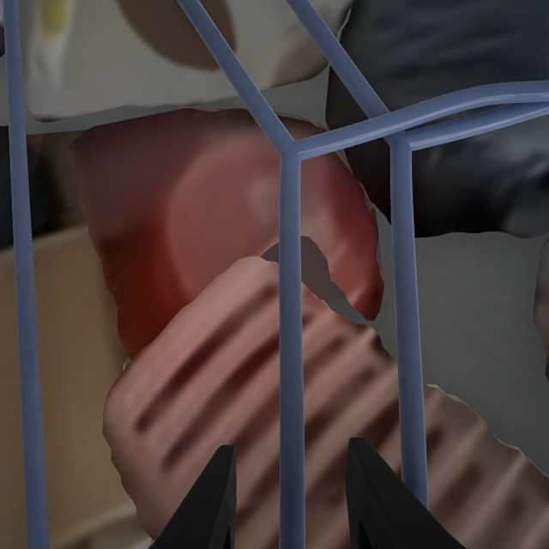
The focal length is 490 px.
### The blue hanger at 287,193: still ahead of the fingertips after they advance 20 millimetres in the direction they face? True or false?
True

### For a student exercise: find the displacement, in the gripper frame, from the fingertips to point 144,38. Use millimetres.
49 millimetres left, then 81 millimetres up, then 115 millimetres forward

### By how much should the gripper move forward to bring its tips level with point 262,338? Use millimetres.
31 millimetres

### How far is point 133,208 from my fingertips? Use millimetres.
90 millimetres

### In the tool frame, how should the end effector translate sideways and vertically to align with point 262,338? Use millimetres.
6 millimetres left, then 11 millimetres up

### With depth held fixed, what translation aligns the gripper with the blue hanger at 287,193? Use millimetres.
0 millimetres left, then 44 millimetres up

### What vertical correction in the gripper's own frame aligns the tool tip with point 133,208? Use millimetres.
34 millimetres up

